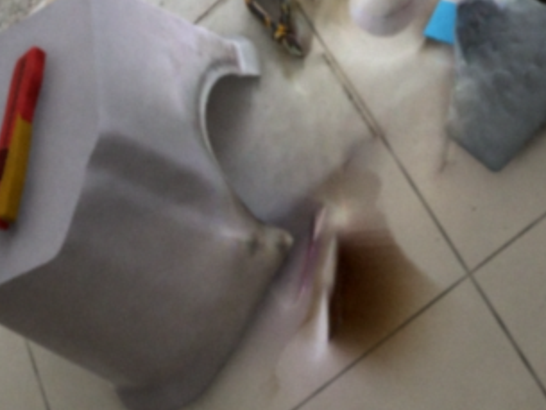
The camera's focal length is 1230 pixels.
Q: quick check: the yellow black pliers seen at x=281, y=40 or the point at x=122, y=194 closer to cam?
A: Looks like the point at x=122, y=194.
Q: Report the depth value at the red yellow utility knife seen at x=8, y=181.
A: Roughly 36.3 inches.
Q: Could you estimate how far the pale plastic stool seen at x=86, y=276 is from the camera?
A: I'd estimate 36.0 inches.
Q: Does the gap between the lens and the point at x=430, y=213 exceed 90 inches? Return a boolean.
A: False
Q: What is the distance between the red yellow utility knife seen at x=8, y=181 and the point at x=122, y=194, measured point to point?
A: Around 3.5 inches.
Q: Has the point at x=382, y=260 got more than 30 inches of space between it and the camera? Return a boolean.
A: True
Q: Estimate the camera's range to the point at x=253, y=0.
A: Around 44.5 inches.
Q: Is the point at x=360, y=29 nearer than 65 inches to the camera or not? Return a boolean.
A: True
